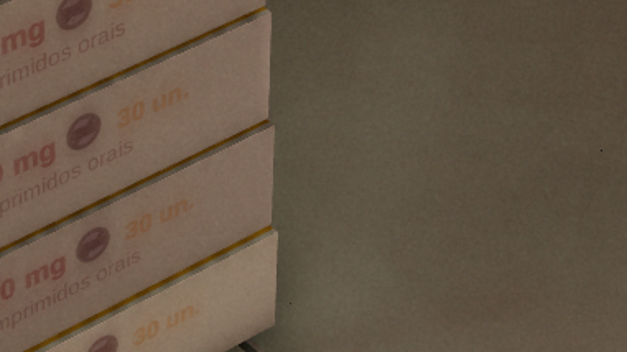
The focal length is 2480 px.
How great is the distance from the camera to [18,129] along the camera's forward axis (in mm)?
376

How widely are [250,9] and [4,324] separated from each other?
0.065 metres

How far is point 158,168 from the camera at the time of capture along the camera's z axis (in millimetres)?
403

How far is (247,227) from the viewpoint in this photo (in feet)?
1.392

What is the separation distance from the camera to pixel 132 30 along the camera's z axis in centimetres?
38.4

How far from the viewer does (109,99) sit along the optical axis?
38.6 cm

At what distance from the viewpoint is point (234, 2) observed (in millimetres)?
397

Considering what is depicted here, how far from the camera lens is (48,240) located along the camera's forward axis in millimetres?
391

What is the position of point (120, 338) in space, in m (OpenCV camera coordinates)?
(-0.032, 0.027, 0.413)

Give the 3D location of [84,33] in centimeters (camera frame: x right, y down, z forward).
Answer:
(-3.5, -2.2, 37.8)

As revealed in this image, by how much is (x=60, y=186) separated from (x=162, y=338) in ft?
0.142

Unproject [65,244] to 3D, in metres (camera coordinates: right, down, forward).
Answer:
(-0.040, 0.011, 0.394)

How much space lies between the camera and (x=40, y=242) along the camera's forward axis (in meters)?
0.390

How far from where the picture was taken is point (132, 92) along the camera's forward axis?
38.9 centimetres

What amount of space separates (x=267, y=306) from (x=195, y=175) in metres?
0.039
